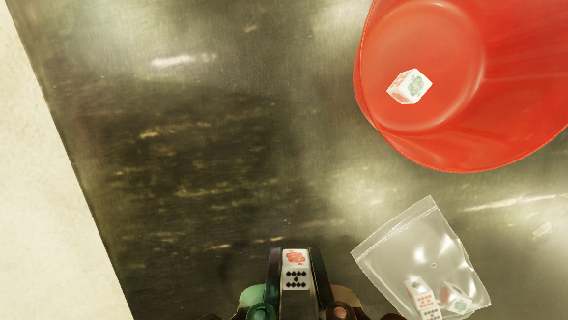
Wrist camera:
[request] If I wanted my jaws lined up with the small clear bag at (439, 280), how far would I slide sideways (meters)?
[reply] My estimate is 0.117m right.
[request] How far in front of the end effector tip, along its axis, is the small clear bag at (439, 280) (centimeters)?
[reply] Still 2.5cm.
